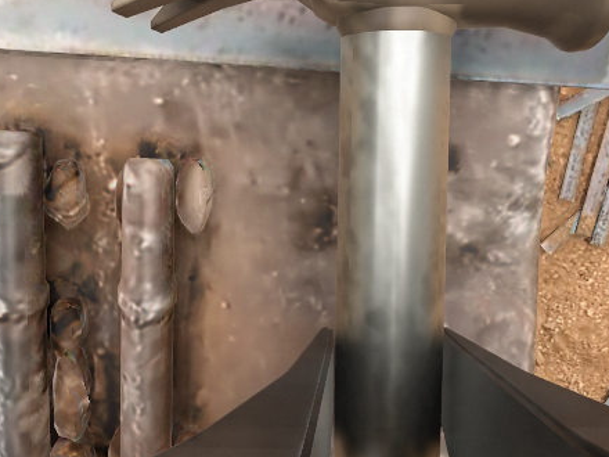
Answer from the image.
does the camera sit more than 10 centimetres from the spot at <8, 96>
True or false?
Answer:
True.
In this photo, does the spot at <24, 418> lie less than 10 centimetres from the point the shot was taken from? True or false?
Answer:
False.
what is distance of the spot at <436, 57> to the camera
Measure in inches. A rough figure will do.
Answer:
Somewhere near 3 inches.
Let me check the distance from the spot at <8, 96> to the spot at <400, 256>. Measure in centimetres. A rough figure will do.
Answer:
About 13 centimetres.
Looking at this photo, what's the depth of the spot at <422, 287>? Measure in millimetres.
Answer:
The depth is 94 millimetres.
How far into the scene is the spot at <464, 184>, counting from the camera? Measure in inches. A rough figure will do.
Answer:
Estimated at 6 inches.
